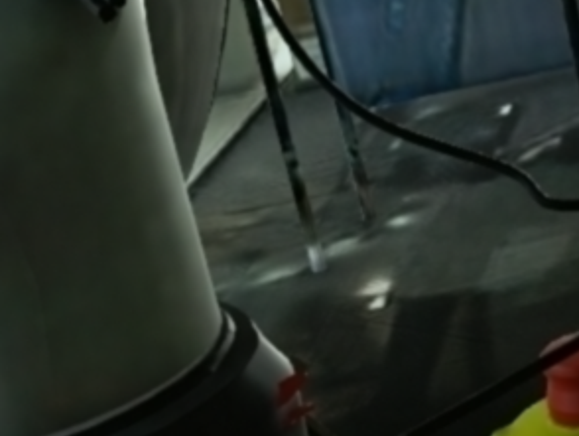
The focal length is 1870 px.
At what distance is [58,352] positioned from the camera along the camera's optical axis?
17.43 inches

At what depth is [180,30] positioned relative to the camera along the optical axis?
6.388ft

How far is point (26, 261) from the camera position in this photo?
436 millimetres

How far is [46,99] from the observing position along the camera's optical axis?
436mm

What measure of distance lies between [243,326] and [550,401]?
224 mm

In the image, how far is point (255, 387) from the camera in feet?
1.518

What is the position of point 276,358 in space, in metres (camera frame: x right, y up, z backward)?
(-0.003, -0.036, -0.481)

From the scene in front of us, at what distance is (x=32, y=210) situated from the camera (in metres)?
0.435

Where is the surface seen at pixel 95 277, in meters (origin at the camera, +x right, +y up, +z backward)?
(-0.046, -0.014, -0.445)

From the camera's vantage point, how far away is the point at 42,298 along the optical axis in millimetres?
439

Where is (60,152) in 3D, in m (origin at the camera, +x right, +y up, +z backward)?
(-0.053, 0.015, -0.438)

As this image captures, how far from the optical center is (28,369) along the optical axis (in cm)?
44.1

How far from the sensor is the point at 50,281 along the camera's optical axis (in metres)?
0.439
